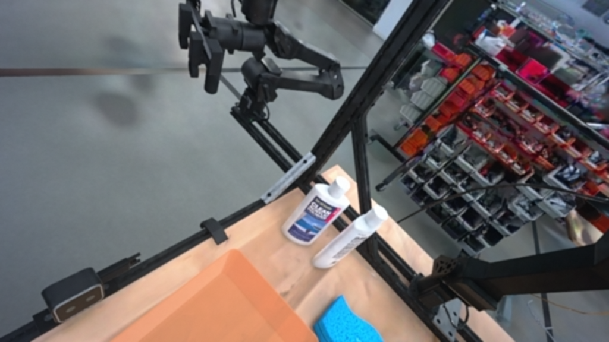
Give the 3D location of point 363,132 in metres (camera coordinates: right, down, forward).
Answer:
(0.109, -0.071, 0.478)

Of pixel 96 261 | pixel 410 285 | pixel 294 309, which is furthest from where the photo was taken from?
pixel 96 261

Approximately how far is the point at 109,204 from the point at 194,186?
399mm

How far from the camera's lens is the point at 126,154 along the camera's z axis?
141.3 centimetres

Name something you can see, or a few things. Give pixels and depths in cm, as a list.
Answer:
- white bottle [305,218]: 46.6 cm

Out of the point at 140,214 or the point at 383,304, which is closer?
the point at 383,304

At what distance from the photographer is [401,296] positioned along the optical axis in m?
0.542

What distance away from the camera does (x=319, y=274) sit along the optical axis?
0.495 metres

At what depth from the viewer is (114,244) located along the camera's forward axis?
3.635 ft

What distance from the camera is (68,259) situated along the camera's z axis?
1.005 metres

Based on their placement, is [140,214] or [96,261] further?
[140,214]

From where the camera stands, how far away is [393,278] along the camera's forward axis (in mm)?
539

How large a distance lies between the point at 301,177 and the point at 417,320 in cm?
38.7

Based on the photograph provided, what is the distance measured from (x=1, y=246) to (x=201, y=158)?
902 millimetres

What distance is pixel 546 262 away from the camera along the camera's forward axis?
33.9cm

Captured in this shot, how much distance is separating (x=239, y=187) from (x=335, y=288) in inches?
48.16

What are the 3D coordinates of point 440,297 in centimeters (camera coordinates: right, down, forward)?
(26.1, 24.3, 49.2)

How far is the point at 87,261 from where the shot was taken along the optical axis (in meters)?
1.027
